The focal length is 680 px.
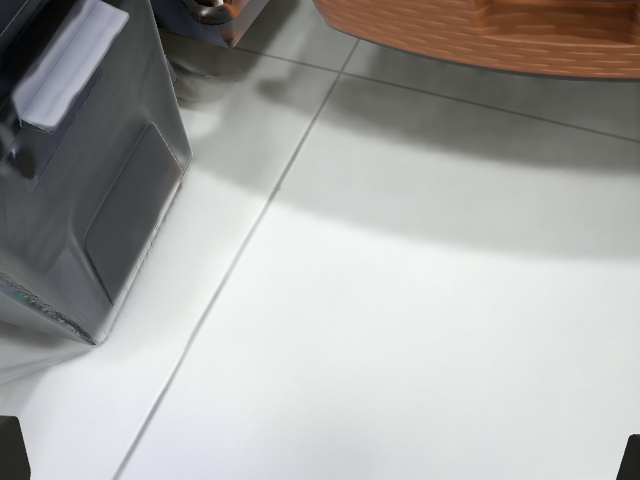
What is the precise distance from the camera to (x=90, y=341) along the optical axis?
1.895ft

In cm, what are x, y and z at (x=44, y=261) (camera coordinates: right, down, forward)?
(-19.1, 1.5, 47.0)

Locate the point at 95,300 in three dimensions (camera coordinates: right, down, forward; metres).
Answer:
(-0.185, 0.050, 0.557)

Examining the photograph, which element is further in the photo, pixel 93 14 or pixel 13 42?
pixel 93 14

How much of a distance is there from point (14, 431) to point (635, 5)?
448 millimetres

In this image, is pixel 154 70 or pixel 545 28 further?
pixel 154 70

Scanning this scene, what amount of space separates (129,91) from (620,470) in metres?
0.484

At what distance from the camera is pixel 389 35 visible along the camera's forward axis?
1.818ft

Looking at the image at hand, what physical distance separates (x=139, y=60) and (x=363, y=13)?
180 mm

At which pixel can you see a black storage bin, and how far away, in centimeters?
[47,303], 49.5 centimeters

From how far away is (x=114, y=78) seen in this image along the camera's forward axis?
50.0 centimetres

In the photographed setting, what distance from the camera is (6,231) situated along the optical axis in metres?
0.420

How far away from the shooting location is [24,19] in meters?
0.389

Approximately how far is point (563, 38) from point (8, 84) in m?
0.360

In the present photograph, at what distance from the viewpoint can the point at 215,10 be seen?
0.613 meters

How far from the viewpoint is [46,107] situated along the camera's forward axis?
394 mm

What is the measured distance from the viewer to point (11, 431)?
0.354 feet
